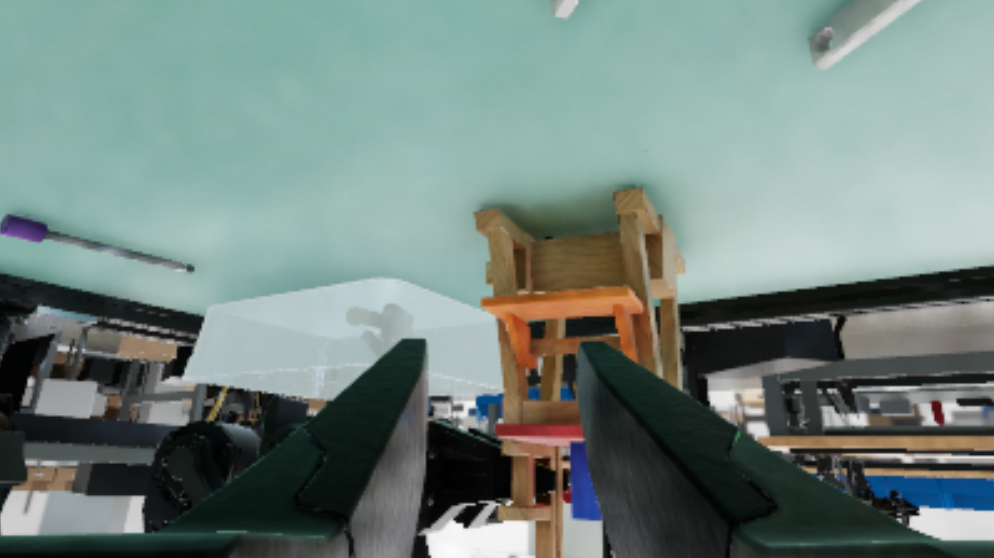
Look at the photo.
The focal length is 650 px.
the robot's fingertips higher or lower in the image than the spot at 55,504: Higher.
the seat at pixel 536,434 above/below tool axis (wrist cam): Down 5.3 in.
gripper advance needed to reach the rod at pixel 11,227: 10.7 in.
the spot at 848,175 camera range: 12.1 in.
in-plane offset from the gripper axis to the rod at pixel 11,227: Left 11.1 in; down 2.7 in.
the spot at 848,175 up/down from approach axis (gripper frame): Down 0.7 in.
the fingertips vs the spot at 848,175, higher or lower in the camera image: Lower.
